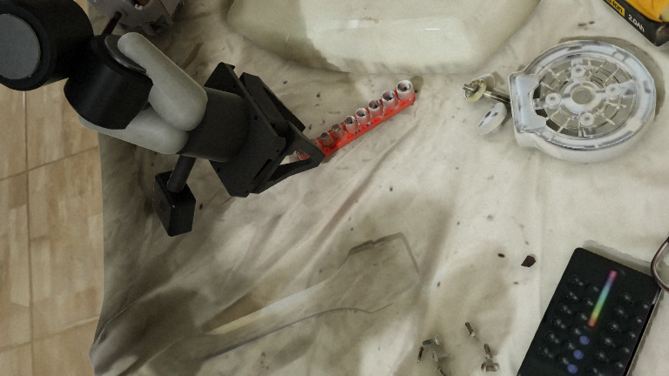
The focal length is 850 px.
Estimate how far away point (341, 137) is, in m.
0.776
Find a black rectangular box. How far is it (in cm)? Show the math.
Location: (614, 308)
Endpoints: (546, 310), (638, 348)
Size in pixels = sqrt((638 - 546)**2 + (348 - 310)**2) = 100 px
Actual size ~ 7.0 cm
Depth = focal length * actual size / size in pixels = 850 * 7.0 / 100 = 59.5 cm
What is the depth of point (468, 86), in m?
0.763
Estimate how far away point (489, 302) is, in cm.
67.5
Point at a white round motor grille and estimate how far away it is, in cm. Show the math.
Location: (532, 123)
Endpoints: (510, 100), (655, 100)
Size in pixels = 655 - 510 = 145 px
Actual size ~ 11.9 cm
Depth = focal length * actual size / size in pixels = 850 * 11.9 / 145 = 69.8 cm
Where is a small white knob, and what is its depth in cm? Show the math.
Location: (499, 112)
Endpoints: (480, 134), (505, 108)
Size in pixels = sqrt((505 - 480)**2 + (134 - 108)**2) = 36 px
Actual size ~ 3.2 cm
Depth = focal length * actual size / size in pixels = 850 * 3.2 / 36 = 75.6 cm
